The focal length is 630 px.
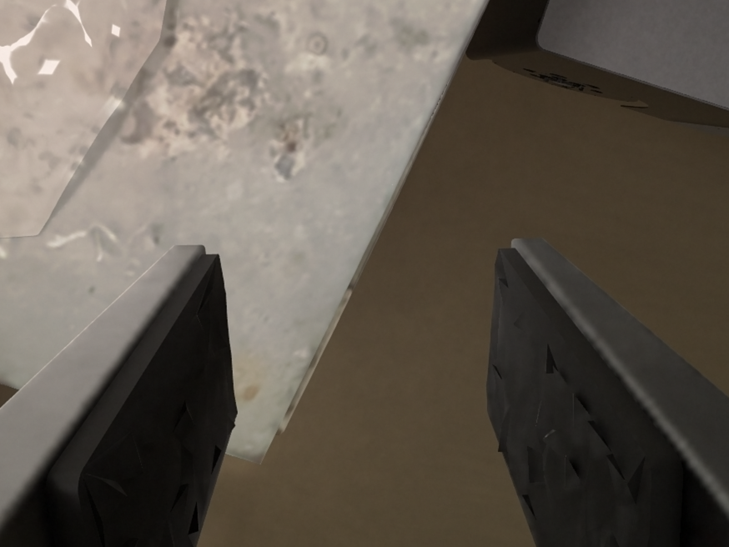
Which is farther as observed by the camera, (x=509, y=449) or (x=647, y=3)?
(x=647, y=3)

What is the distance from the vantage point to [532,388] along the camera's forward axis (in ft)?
0.203

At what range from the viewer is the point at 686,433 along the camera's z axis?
1.55 inches

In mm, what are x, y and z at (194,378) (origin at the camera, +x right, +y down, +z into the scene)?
(-17, 11, 63)

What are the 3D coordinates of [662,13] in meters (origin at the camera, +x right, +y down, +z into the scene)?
(0.254, -0.221, 0.539)

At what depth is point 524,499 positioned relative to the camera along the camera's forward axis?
0.209ft

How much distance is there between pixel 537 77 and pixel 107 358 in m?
0.833

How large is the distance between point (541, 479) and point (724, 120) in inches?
27.96

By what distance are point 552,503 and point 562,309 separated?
18mm

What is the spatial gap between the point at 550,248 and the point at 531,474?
0.089 feet

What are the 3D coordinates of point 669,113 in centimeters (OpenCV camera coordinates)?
(35.8, -18.7, 74.1)

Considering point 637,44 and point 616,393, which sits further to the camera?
point 637,44

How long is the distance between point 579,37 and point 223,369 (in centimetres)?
54.8

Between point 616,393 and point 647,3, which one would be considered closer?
point 616,393

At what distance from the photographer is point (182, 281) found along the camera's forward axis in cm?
6.8

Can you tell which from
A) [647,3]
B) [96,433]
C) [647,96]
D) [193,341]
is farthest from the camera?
[647,96]

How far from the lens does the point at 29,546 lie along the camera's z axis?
35 millimetres

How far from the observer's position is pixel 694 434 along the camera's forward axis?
0.039m

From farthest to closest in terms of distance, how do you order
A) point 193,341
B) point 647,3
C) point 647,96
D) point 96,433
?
point 647,96 → point 647,3 → point 193,341 → point 96,433

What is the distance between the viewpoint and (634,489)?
40 millimetres

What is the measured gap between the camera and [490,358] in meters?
0.081

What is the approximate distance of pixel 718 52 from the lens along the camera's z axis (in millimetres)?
552

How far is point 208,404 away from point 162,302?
0.044 feet
